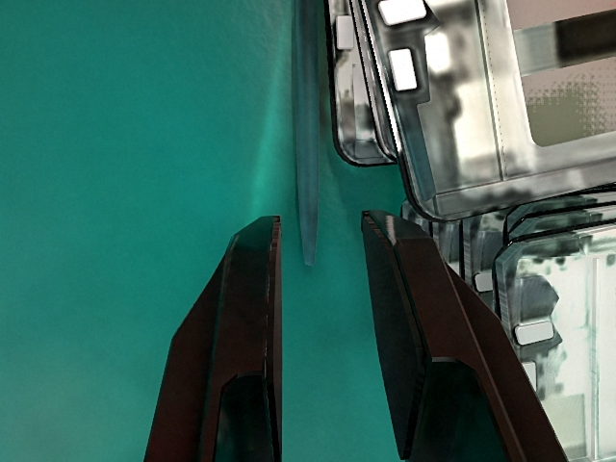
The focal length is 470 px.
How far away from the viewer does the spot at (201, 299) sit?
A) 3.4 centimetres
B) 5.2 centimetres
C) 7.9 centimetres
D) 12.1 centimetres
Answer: C
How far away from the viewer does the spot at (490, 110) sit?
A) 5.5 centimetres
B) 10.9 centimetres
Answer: B
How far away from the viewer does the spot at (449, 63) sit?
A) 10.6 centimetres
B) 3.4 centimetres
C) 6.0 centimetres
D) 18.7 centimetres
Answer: A
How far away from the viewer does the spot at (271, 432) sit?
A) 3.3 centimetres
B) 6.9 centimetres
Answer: B
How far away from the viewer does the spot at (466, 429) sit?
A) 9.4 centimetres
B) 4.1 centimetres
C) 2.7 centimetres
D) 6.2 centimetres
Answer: D
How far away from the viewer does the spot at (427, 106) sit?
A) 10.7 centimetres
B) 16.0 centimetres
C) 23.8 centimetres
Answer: A
